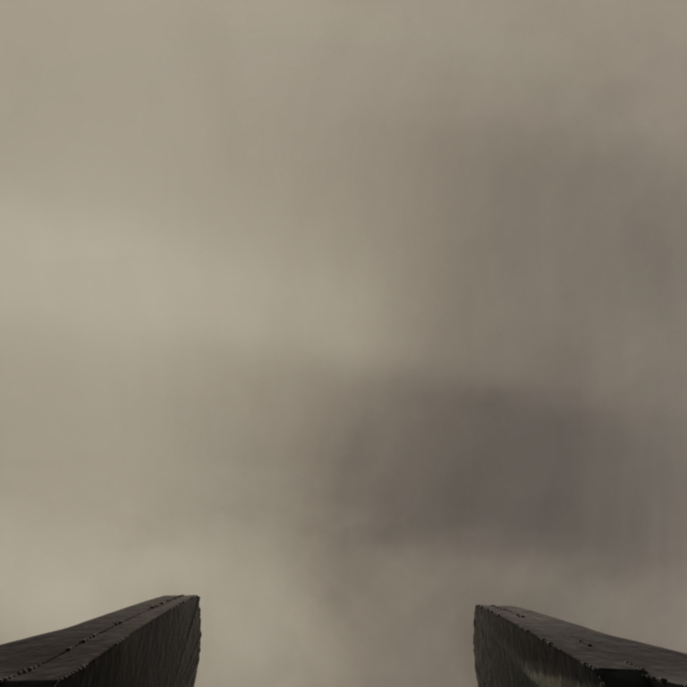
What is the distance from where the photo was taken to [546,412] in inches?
6.81

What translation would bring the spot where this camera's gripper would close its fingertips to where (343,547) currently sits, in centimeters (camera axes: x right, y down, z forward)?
(0.1, 0.8, 5.7)

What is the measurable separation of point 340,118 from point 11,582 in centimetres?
13.4

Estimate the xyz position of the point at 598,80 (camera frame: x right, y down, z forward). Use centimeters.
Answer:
(6.0, -6.2, 17.2)

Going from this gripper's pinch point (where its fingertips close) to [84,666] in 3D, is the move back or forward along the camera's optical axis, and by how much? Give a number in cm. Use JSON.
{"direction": "back", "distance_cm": 5.1}

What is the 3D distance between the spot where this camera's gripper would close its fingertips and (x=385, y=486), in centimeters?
5.8

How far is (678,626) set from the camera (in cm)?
17.4

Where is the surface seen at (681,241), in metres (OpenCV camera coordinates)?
(0.080, -0.024, 0.172)

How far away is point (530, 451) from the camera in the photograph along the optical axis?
0.568 ft

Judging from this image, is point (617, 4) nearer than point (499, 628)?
No

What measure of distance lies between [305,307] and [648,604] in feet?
0.35

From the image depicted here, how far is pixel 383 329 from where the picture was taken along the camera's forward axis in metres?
0.17

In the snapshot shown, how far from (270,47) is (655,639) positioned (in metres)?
0.17

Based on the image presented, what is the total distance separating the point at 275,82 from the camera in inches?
6.74

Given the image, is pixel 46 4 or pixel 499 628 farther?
pixel 46 4

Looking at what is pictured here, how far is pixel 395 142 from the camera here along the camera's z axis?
0.563 ft

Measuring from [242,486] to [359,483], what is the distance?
0.03 meters

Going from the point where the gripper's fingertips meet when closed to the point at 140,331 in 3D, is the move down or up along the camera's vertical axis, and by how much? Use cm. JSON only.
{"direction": "up", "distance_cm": 4.4}

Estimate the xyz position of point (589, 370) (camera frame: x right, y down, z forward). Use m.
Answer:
(0.058, 0.006, 0.173)

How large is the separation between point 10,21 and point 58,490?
11.0cm

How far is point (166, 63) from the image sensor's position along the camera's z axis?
17.1 centimetres

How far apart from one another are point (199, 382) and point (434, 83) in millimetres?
89

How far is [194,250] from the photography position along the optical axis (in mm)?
172

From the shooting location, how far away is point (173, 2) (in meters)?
0.17
